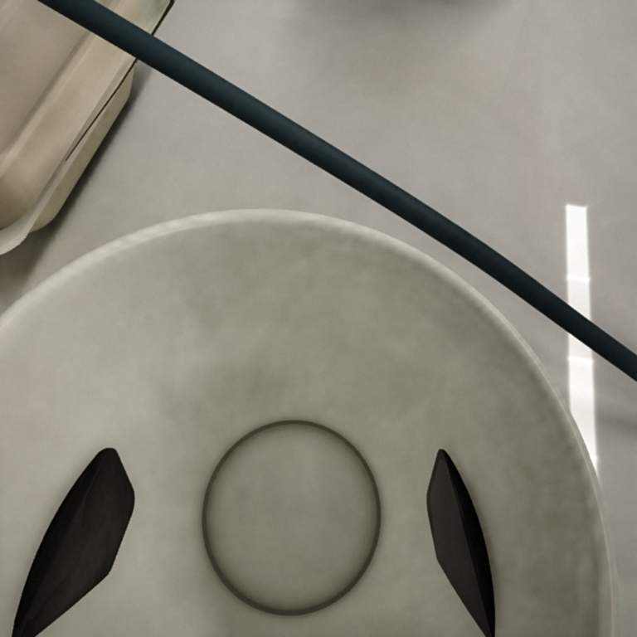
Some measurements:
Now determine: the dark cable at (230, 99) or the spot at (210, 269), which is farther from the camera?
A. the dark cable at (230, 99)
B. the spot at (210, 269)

A

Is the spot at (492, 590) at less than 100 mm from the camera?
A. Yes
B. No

A

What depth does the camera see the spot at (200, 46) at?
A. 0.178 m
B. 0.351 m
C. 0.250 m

C

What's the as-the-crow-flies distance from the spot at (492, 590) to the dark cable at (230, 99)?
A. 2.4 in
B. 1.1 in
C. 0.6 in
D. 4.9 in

D

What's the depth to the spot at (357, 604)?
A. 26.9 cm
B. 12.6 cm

B

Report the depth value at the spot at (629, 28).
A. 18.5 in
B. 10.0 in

B

